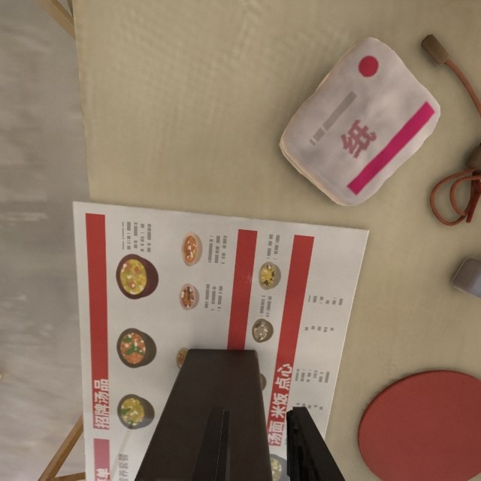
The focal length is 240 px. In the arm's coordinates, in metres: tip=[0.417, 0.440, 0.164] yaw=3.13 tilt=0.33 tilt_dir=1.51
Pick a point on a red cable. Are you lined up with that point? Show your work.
Red cable: pixel (472, 160)
Where the gripper would land: (250, 299)
Offset right in the image ≈ 0.201 m
Offset up in the image ≈ 0.143 m
Image right, in the arm's axes = (cos(yaw), sin(yaw)) = (cos(3.13), sin(3.13)) = (-1.000, 0.012)
Image up, in the arm's axes = (-sin(yaw), cos(yaw)) = (-0.012, -1.000)
Move = offset right × image right + offset up × image up = 0.201 × (-1.000, 0.012) + 0.143 × (-0.012, -1.000) = (-0.203, -0.141) m
New position = tip + move = (0.417, 0.440) + (-0.203, -0.141) = (0.214, 0.299) m
Distance to move = √((-0.203)² + (-0.141)²) = 0.247 m
Lined up (within 0.02 m)? 0.247 ≥ 0.02, so no
